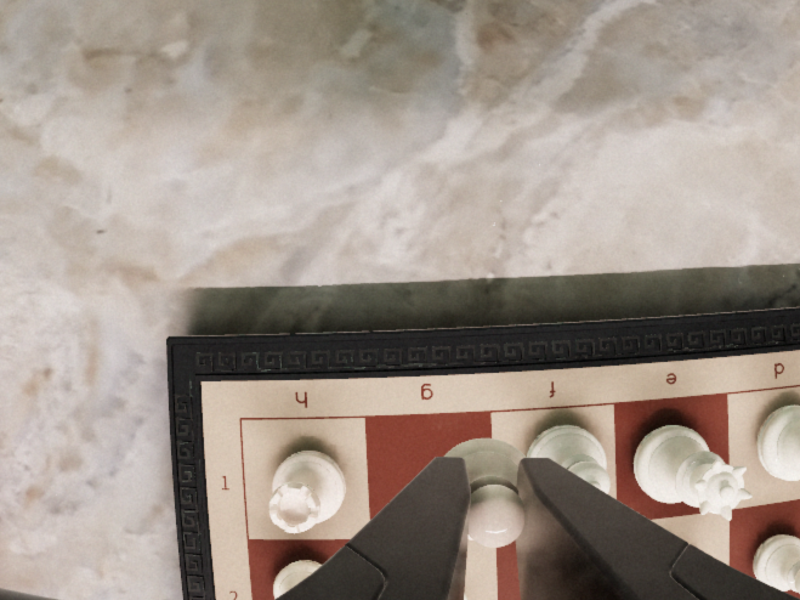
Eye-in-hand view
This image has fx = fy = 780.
> State whether the white chess queen located at (699, 484) appears left or right of the gripper.
A: left B: right
B
> Give me the side offset to the white chess rook located at (301, 477), measured from the fingertips.
A: 3.7 cm left B: 3.7 cm right
A
> How far does the white chess rook located at (301, 477) lie from the point of view of this shot?
A: 17.3 cm B: 4.6 cm C: 8.9 cm D: 33.5 cm
A
> distance camera the white chess queen located at (699, 484)
A: 14.9 cm B: 3.3 cm C: 7.0 cm
A
